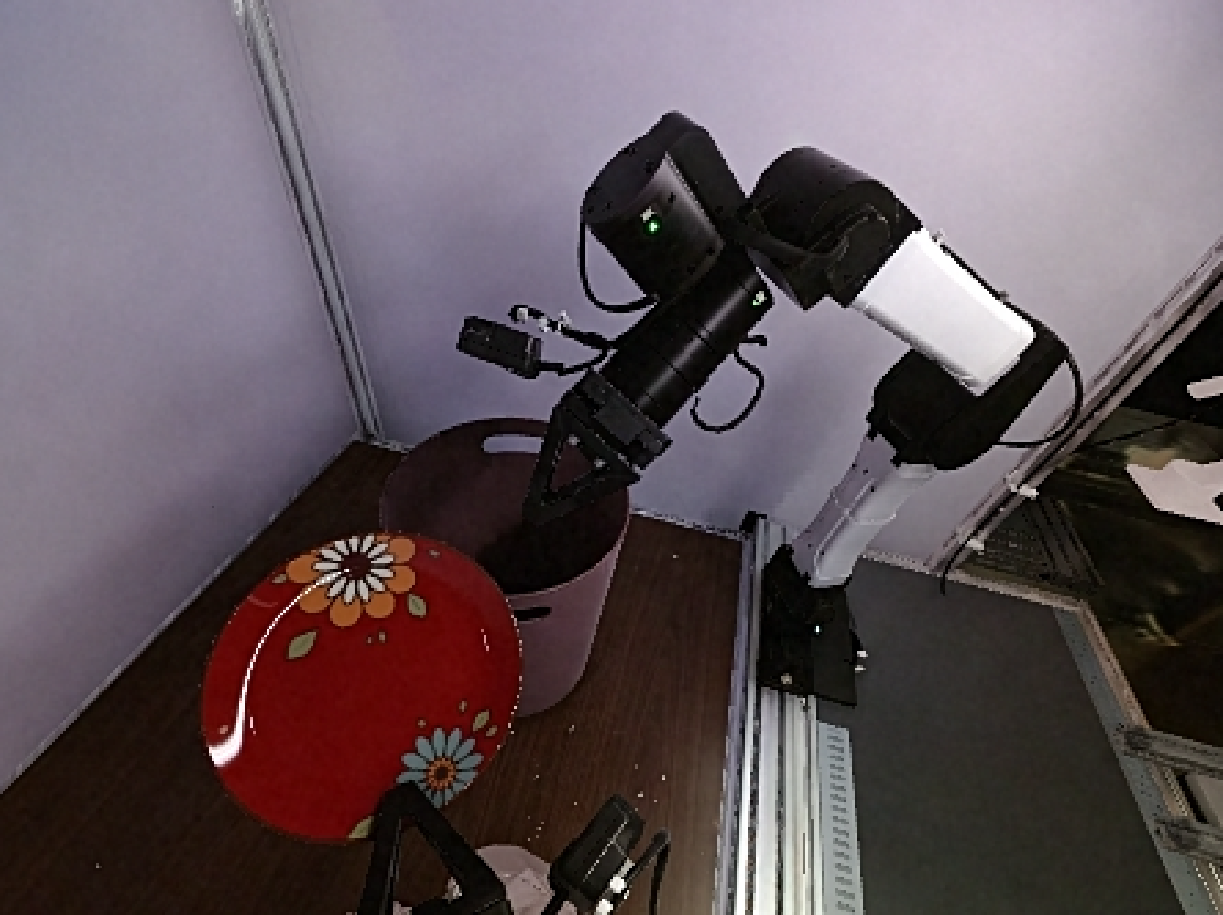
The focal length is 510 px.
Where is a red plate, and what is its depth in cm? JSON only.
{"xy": [397, 638], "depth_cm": 29.7}
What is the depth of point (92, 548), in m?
0.547
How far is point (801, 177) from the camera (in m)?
0.281
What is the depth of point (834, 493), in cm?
54.9
